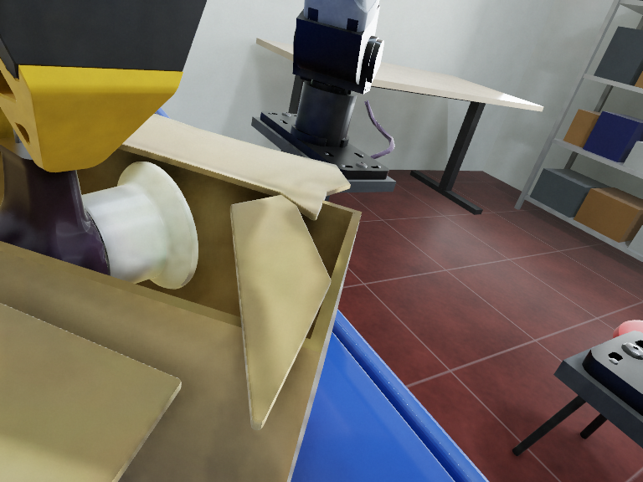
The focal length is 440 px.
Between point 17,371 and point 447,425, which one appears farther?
point 447,425

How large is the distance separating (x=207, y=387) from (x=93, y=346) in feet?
0.090

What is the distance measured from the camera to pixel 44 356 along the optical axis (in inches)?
3.01

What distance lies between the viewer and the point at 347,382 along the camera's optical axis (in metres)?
0.230

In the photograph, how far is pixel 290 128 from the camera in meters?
0.526

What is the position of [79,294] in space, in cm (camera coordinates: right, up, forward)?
(-5.3, -1.2, 9.5)

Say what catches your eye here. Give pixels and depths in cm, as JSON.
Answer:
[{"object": "stool", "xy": [547, 428], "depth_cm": 113.2}]

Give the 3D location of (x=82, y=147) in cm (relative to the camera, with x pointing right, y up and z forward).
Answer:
(-5.9, 2.3, 10.8)

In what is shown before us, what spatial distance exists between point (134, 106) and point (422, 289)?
1843 millimetres

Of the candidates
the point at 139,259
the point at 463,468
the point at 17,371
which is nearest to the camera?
the point at 17,371

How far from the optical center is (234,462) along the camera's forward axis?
10.9 centimetres

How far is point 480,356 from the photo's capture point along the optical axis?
1.549 metres

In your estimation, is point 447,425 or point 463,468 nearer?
point 463,468

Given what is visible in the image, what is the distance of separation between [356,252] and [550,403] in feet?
3.169

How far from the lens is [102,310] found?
0.313 ft

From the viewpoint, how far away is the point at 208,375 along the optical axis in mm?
98

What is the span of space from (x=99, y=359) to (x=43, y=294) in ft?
0.093

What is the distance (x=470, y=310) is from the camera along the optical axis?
1807 millimetres
